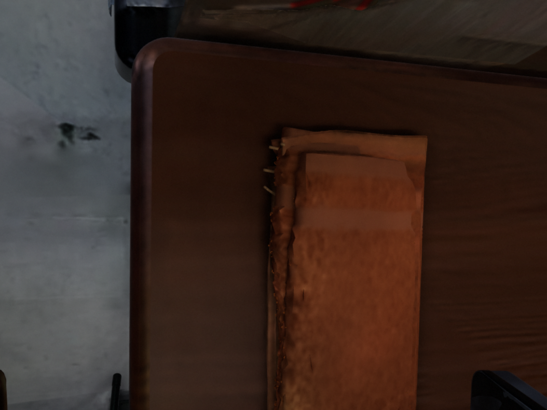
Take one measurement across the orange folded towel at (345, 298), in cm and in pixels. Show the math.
True span ≈ 8.4 cm
Edges: (266, 295), (420, 301)
Span in pixels = √((420 - 266)² + (301 - 295)²) = 154 px
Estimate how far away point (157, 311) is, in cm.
22.5
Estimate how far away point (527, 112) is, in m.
0.274
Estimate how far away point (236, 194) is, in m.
0.232
